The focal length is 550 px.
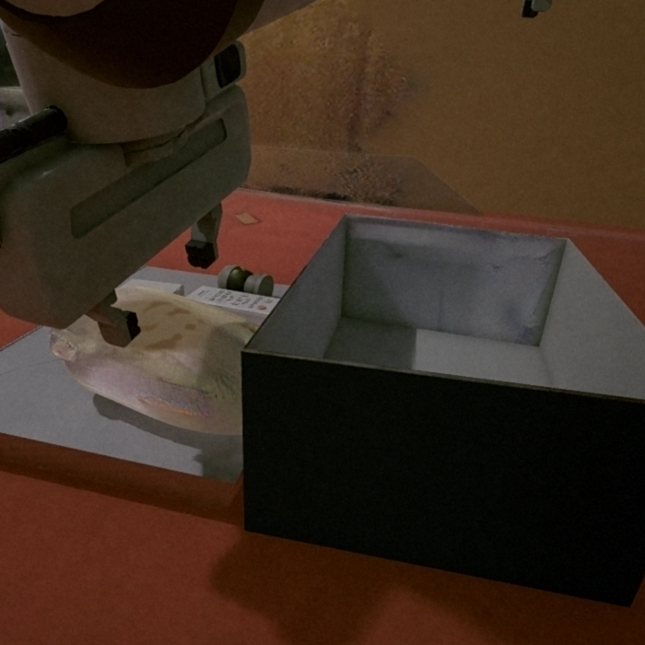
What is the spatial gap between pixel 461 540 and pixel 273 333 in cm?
16.7

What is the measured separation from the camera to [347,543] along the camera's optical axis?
0.34 metres

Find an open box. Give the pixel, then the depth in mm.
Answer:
(394,396), 288 mm

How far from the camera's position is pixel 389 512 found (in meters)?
0.32

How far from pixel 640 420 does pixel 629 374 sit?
0.10 metres

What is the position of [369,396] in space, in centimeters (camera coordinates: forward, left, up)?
(29.1, -2.5, -3.9)

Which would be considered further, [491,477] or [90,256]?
[491,477]

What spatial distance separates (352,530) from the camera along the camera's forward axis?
331mm

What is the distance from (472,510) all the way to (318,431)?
0.319ft

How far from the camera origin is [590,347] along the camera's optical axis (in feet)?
1.46

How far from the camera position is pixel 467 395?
0.916ft

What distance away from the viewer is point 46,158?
25.0cm

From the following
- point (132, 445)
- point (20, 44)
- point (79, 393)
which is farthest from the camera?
point (79, 393)

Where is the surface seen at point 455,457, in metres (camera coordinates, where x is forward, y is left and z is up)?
(0.297, -0.072, -0.073)

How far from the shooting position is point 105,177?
0.27 m

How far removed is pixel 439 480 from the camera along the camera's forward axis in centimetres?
30.5

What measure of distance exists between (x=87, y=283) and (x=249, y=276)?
33.0cm

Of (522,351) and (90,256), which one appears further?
(522,351)
